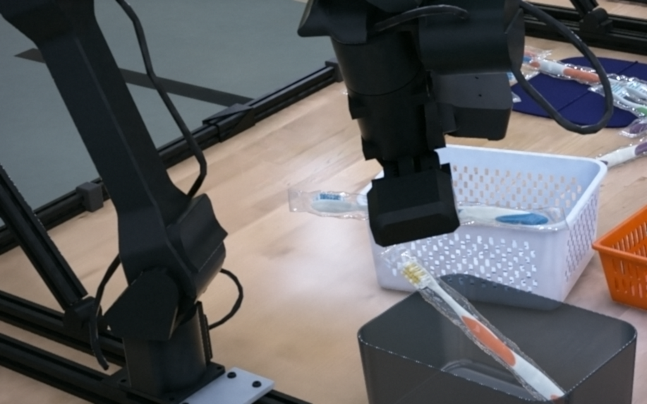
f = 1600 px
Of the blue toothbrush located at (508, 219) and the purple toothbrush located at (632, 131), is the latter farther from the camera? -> Yes
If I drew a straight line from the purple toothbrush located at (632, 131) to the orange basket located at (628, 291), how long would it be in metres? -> 0.37
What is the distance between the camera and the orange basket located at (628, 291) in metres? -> 1.38
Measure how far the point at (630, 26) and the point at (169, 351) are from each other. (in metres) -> 0.97
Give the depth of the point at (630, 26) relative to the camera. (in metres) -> 2.01
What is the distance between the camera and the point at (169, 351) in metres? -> 1.25
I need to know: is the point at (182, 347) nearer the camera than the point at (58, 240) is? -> Yes
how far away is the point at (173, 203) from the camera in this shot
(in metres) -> 1.23
